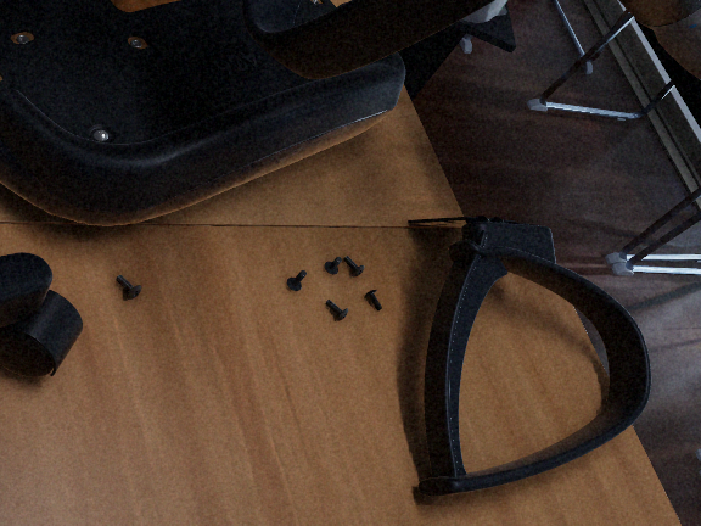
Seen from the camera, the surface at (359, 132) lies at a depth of 94.3 cm.
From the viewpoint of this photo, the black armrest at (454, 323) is 83.3 cm away.
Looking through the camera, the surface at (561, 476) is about 90.6 cm away.
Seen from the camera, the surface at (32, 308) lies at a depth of 65.1 cm.
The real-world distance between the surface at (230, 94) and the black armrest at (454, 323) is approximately 28.2 cm.
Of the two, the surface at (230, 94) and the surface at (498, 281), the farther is the surface at (498, 281).
